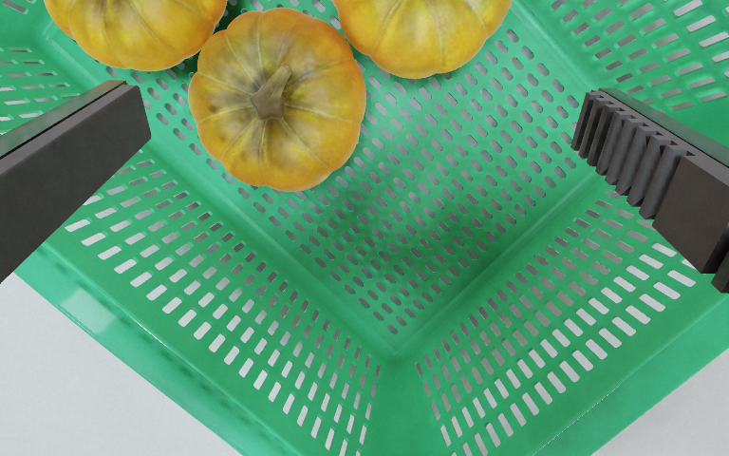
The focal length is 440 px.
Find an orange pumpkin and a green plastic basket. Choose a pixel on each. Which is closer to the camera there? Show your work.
Orange pumpkin: pixel (301, 118), depth: about 18.7 cm
Green plastic basket: pixel (180, 359), depth: about 16.6 cm
Depths: 16.6 < 18.7
Closer to the camera: green plastic basket
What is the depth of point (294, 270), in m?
0.257
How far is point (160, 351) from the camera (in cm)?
16.6
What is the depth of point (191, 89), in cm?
19.3
